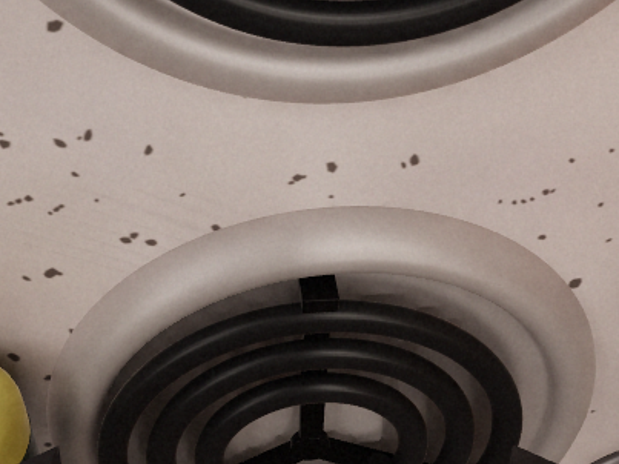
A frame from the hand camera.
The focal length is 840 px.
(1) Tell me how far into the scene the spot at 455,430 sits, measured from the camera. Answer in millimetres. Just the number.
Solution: 208
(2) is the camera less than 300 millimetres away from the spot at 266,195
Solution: yes
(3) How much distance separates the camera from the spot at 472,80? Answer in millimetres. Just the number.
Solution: 159
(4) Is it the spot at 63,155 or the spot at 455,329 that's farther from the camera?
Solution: spot at 455,329
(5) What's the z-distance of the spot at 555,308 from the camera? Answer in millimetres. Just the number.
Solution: 192
